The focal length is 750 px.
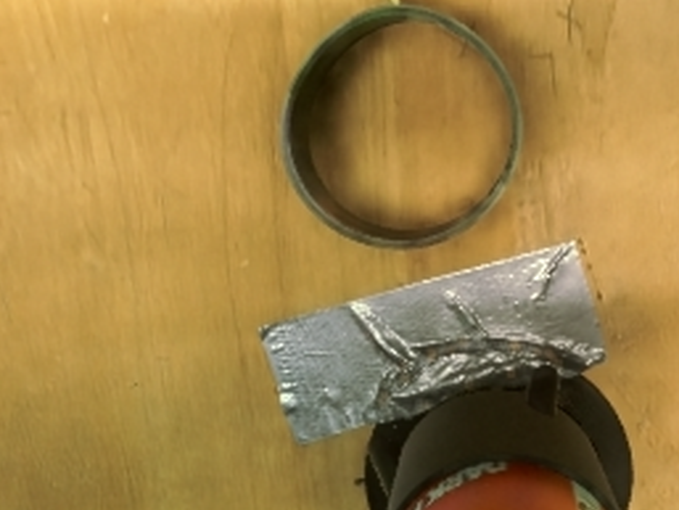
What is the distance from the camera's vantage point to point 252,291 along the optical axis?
29.8cm

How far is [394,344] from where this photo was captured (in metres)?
0.290

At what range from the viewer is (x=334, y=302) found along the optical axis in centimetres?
29.2

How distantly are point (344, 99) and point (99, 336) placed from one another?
13.2cm

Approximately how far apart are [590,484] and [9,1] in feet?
0.860

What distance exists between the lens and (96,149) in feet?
0.982

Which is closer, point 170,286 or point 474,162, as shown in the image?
point 474,162

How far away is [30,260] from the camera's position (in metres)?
0.313

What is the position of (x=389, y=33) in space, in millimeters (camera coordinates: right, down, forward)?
(21, -81, 270)

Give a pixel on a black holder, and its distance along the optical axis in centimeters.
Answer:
[389,371], 29.2 centimeters

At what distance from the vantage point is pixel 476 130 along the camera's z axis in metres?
0.270

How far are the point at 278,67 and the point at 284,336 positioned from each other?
0.101m

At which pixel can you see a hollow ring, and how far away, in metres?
[323, 48], 0.247 metres

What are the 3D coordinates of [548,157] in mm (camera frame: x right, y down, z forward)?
(79, -36, 266)

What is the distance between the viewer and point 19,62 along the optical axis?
299 mm

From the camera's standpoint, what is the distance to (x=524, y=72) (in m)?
0.263

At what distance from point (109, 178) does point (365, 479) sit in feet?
0.493
